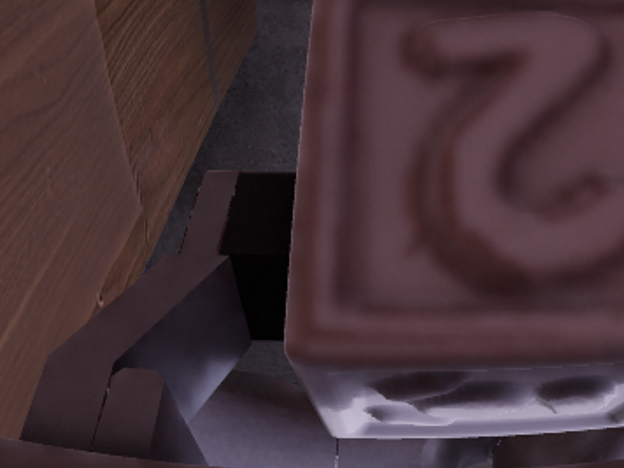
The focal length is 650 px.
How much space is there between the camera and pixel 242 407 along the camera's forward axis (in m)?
0.556

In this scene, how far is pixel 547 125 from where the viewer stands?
68mm

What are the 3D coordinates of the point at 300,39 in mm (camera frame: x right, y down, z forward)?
(-18, -267, 865)

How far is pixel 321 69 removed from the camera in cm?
7.2

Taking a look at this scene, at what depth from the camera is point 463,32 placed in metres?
0.073

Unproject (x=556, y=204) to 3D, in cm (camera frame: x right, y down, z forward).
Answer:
(2.5, -0.3, 6.3)

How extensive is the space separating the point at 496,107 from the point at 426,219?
0.051ft

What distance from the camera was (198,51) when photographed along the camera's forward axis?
1.984ft

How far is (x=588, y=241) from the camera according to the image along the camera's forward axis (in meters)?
0.060

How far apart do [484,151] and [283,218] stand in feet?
0.086

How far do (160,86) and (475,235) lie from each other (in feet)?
1.602

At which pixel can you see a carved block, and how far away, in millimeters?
[614,186], 62 millimeters

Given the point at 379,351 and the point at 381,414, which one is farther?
the point at 381,414

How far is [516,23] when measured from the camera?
73mm

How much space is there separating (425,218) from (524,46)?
0.026 metres

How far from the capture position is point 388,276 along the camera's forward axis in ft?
0.206
